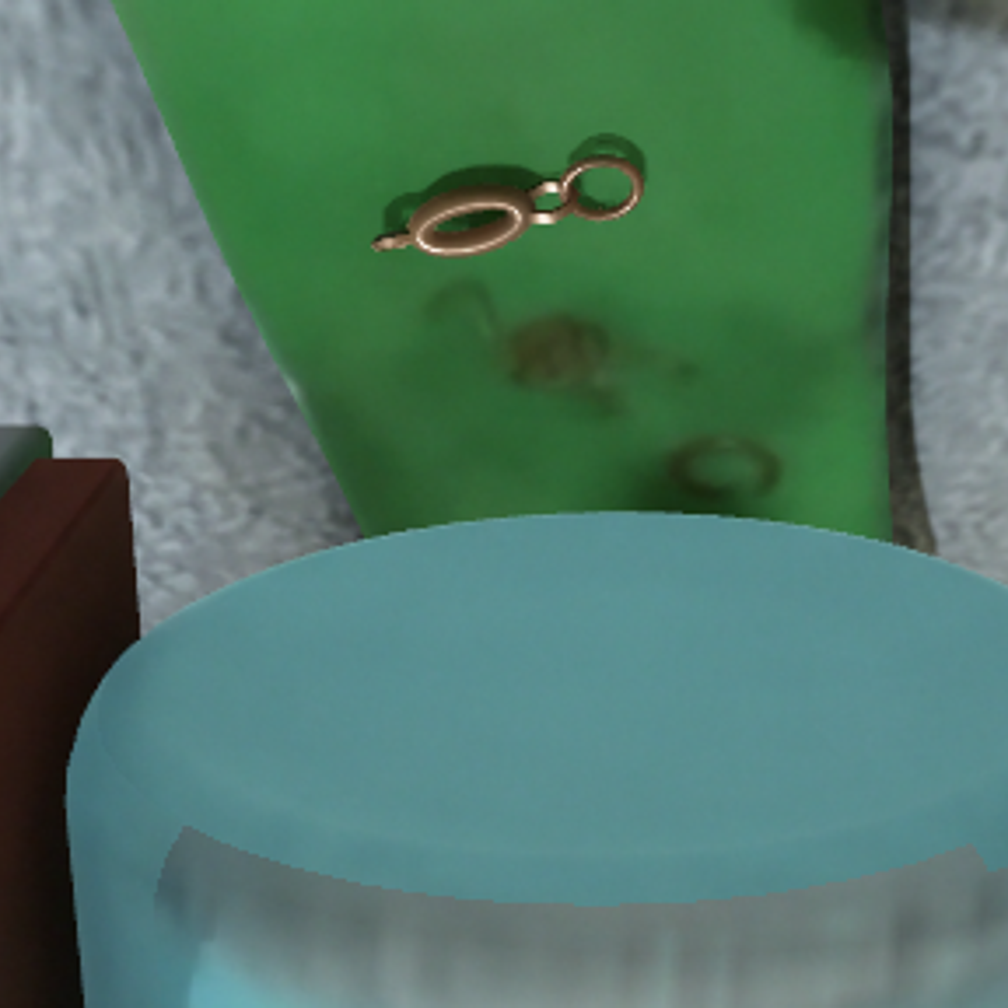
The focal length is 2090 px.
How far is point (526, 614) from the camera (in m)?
0.075
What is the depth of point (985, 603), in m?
0.074
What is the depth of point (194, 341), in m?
0.131
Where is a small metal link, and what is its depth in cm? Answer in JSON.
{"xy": [456, 239], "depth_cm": 11.6}
